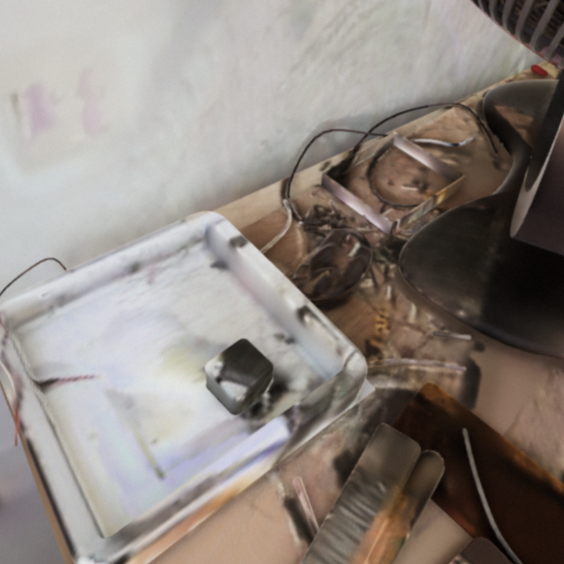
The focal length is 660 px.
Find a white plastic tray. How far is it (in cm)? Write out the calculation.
Position in the image: (97, 401)
Edges: (32, 458), (278, 270)
Size in the image = √((278 − 32)² + (458 − 270)²) = 310 px
Actual size ≈ 21.5 cm
Depth = focal length × actual size / size in the image = 660 × 21.5 / 310 = 45.8 cm
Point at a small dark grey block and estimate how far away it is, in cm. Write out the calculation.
Position in the image: (232, 378)
Edges: (213, 395), (264, 356)
Size in the image = √((264 − 213)² + (395 − 356)²) = 64 px
Actual size ≈ 4.6 cm
Depth = focal length × actual size / size in the image = 660 × 4.6 / 64 = 47.4 cm
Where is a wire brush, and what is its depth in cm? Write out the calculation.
Position in the image: (385, 514)
Edges: (327, 515), (397, 555)
Size in the image = √((397 − 327)² + (555 − 515)²) = 81 px
Actual size ≈ 4.7 cm
Depth = focal length × actual size / size in the image = 660 × 4.7 / 81 = 38.3 cm
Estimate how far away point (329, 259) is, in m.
0.57
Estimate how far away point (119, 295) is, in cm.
53.9
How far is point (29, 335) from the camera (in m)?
0.50
